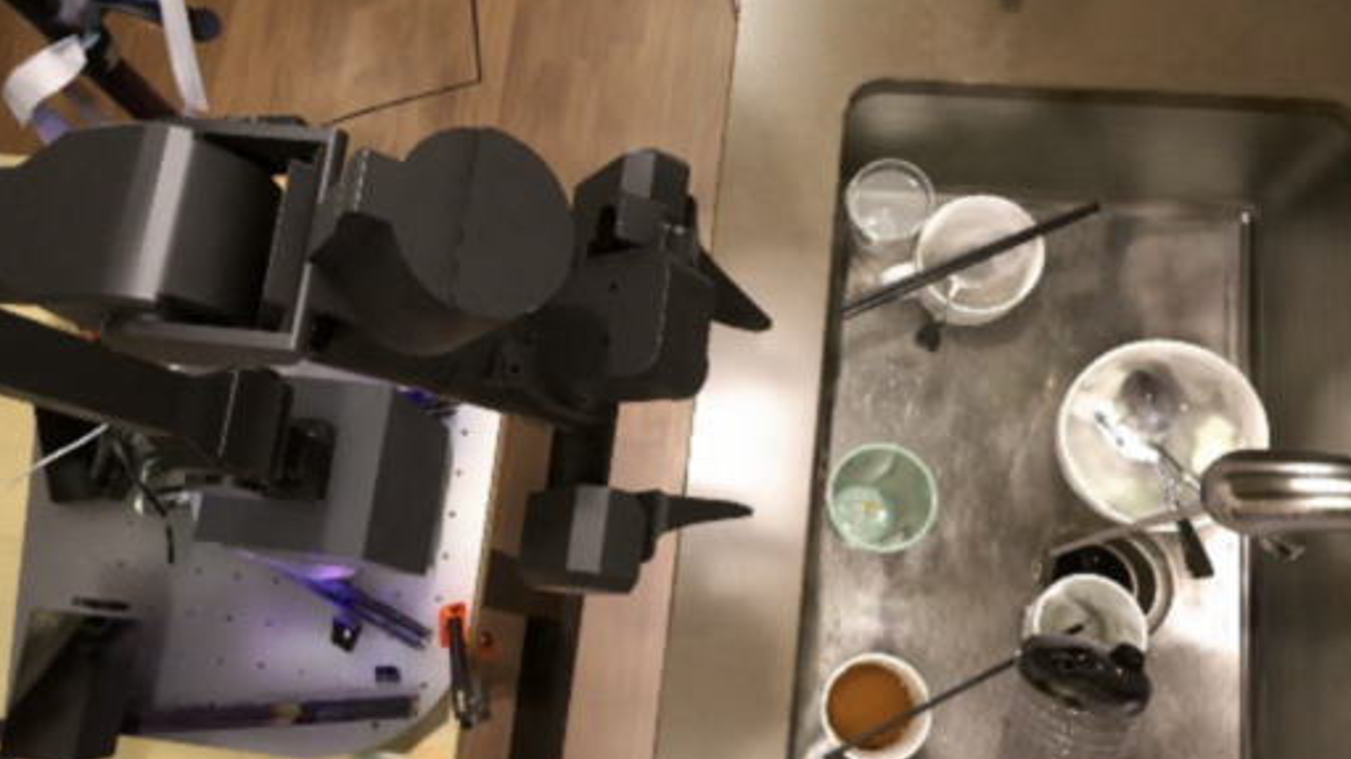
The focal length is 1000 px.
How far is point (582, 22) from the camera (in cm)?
188.9
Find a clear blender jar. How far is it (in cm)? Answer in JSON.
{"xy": [1082, 755], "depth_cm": 72.0}
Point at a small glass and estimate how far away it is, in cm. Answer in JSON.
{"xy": [905, 189], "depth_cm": 91.0}
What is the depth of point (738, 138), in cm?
80.6
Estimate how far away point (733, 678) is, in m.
0.72
